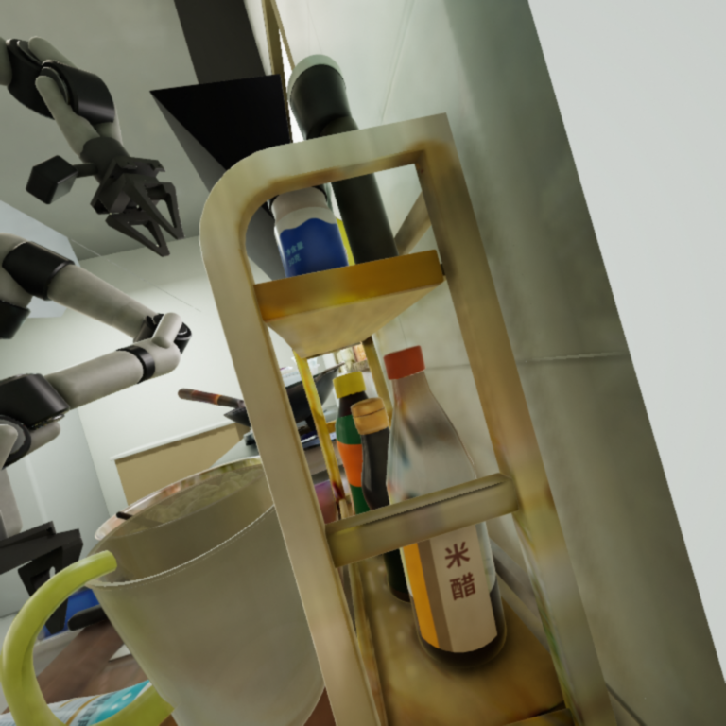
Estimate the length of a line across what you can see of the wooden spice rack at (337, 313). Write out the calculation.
Actual span: about 15.0 cm
Opposite edges: (268, 485), (529, 412)
Span in pixels = sqrt((529 - 268)^2 + (485 - 412)^2) = 271 px
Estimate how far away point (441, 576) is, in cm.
21.1
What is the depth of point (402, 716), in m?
0.205
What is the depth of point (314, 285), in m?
0.164
